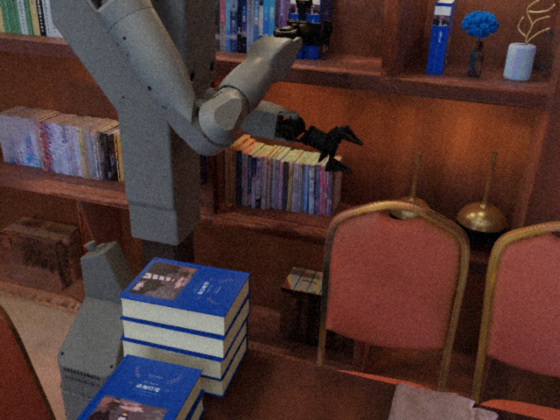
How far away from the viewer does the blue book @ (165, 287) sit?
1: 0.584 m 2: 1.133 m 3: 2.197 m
2
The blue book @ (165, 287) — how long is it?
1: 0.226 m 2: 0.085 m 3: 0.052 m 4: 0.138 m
1
